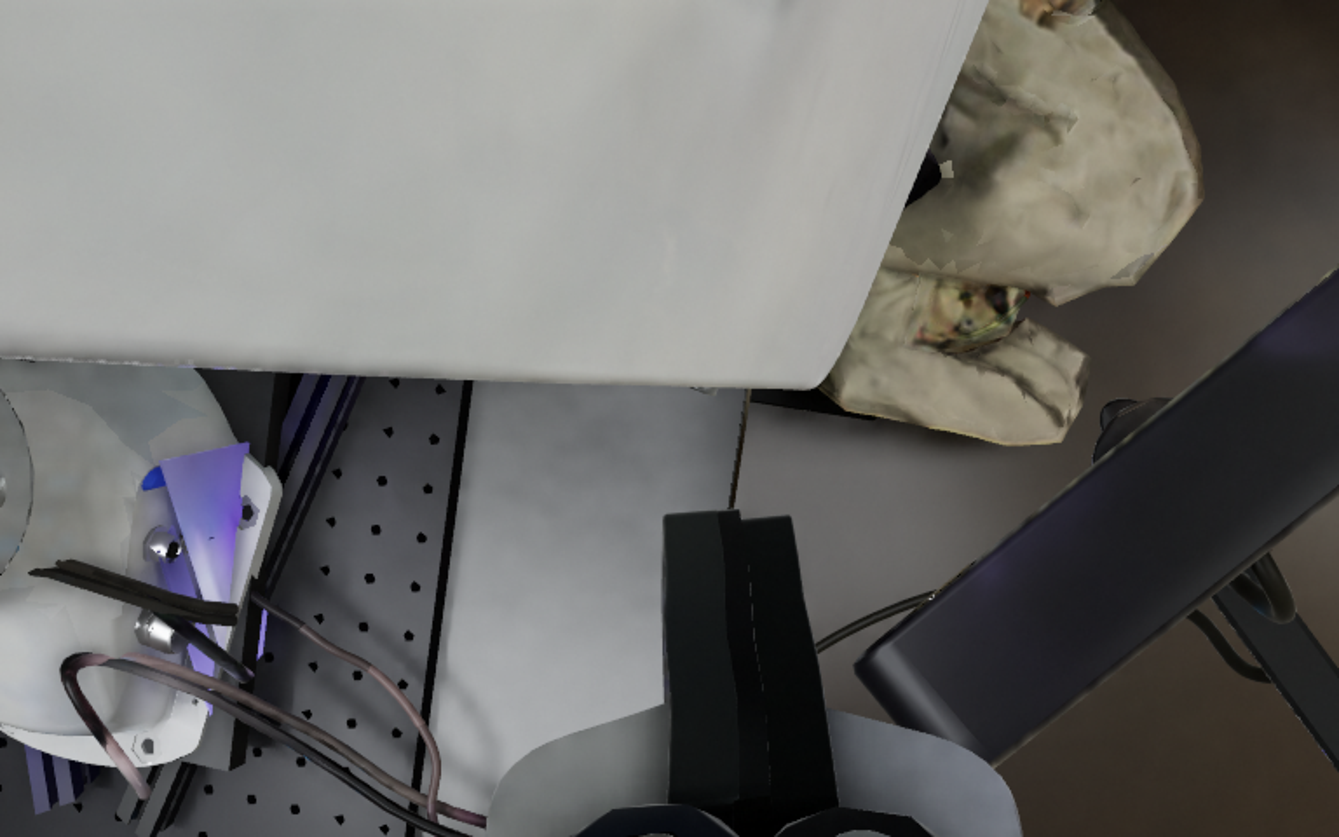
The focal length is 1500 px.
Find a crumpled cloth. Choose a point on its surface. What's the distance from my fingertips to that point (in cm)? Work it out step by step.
Where the fingertips would meet: at (724, 600), depth: about 13.2 cm
Crumpled cloth: at (956, 304), depth: about 151.6 cm
Forward = object depth - fingertip depth = 151.6 - 13.2 = 138.4 cm
Right of the fingertips: about 28.5 cm
Down from the fingertips: about -13.2 cm
Distance = sqrt(forward^2 + right^2 + down^2) = sqrt(138.4^2 + 28.5^2 + (-13.2)^2) = 141.9 cm
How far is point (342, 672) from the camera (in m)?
0.78
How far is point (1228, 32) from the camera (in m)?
1.68
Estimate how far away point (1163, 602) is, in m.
0.31
